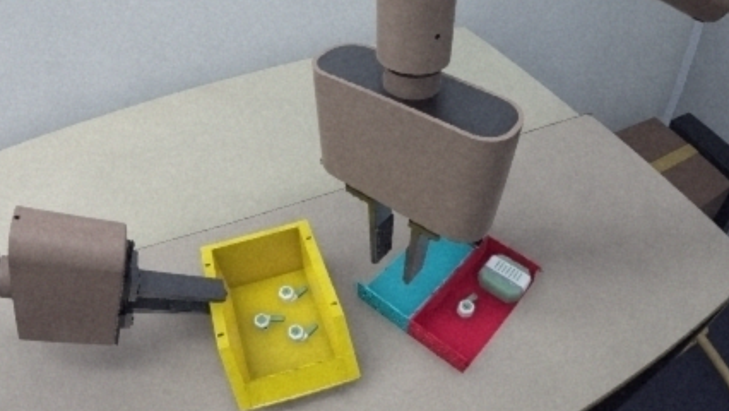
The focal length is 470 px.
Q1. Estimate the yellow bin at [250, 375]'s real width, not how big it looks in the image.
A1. The yellow bin at [250, 375]: about 11.4 cm.

